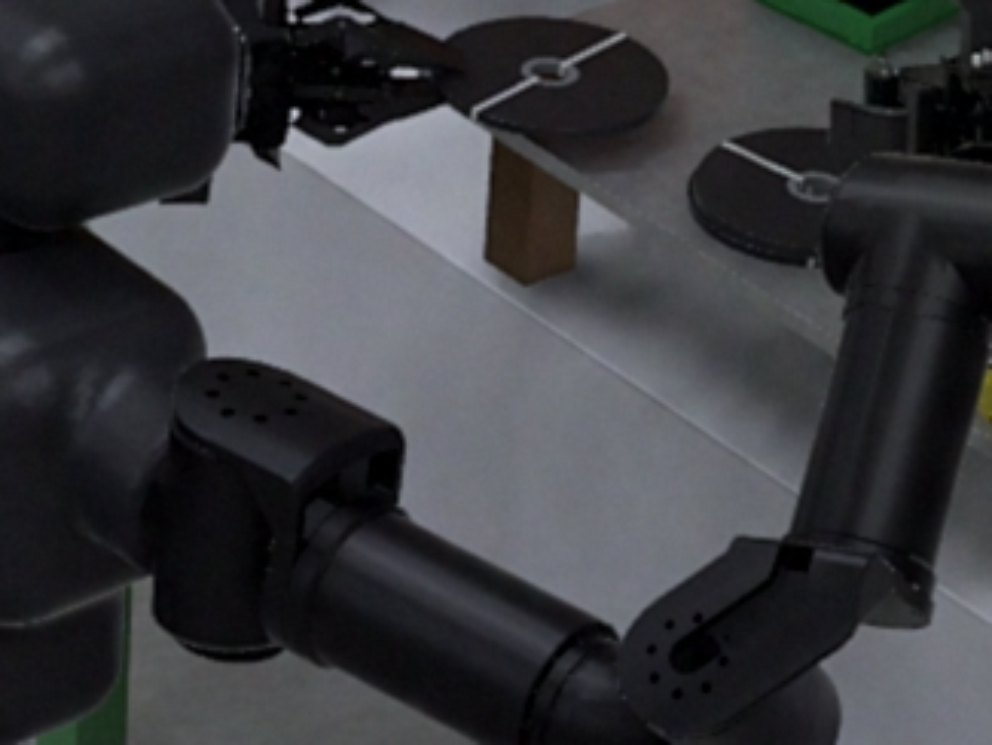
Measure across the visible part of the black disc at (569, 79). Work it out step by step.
Real size ≈ 11.8 cm
Endpoints: (467, 67), (668, 92)
Size in pixels = √((668 - 467)² + (92 - 67)²) = 203 px
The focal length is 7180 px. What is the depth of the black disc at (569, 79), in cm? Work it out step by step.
Distance = focal length · real size / size in pixels = 7180 · 11.8 / 203 = 417.4 cm
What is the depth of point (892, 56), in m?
4.275
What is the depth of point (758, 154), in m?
4.141
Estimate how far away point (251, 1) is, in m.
4.171
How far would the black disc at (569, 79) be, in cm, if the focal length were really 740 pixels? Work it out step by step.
Distance = focal length · real size / size in pixels = 740 · 11.8 / 203 = 43.0 cm
